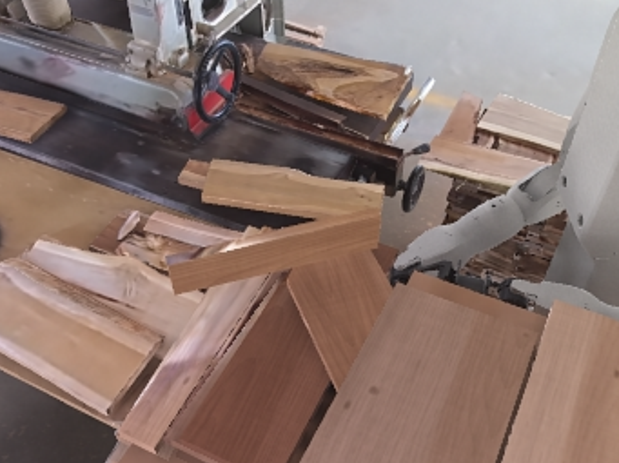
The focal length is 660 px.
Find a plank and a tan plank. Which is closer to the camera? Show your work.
Plank: at (353, 195), depth ≈ 173.1 cm
Tan plank: at (35, 315), depth ≈ 146.6 cm
Depths: 146.6 < 173.1
Answer: tan plank
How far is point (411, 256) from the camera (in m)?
1.54
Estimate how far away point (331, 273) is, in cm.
113.0
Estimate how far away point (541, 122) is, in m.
2.34
